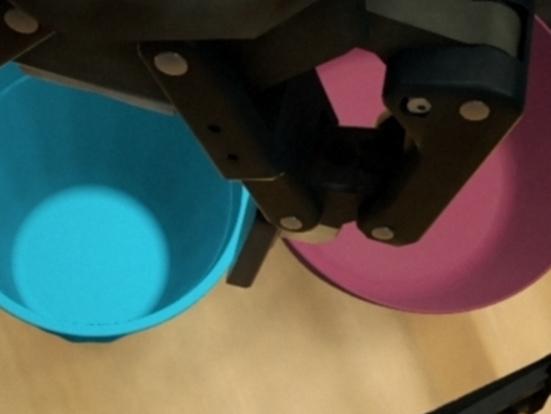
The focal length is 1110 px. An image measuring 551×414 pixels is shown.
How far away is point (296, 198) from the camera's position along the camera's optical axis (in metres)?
0.22

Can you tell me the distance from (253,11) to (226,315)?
0.25 meters

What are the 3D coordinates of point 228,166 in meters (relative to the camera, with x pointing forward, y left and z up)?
(0.207, 0.009, 0.007)

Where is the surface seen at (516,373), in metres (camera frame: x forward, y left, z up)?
(0.149, -0.033, -0.022)

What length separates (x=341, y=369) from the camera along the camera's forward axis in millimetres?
387

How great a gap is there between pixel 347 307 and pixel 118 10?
26.3cm

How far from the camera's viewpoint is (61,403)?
1.208ft

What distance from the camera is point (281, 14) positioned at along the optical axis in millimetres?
153

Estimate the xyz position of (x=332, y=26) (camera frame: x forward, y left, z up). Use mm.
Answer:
(177, -9, 28)

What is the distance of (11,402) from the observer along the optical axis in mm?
366

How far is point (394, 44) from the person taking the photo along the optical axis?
0.19m

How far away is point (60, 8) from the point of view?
0.463 ft

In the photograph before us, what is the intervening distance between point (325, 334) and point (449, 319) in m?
0.05

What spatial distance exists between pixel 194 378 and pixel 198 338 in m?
0.01

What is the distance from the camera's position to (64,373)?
371mm

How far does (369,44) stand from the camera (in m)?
0.19
